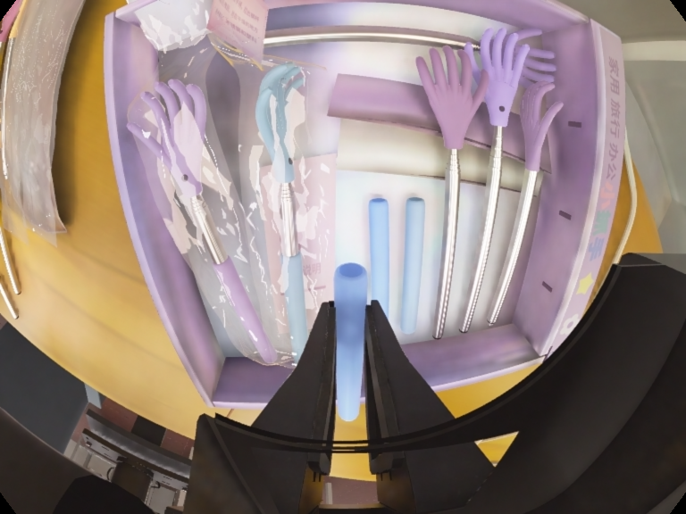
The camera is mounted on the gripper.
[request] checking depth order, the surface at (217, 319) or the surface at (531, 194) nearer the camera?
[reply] surface at (531, 194)
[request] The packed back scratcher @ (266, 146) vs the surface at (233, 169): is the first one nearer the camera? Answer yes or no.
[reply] yes
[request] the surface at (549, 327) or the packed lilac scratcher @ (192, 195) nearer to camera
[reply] packed lilac scratcher @ (192, 195)
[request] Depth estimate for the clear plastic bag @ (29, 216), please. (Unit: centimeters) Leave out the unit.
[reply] 13.9
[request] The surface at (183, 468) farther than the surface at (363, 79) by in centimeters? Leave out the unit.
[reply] 18.5
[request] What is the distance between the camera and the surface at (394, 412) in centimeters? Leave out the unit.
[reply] 6.0
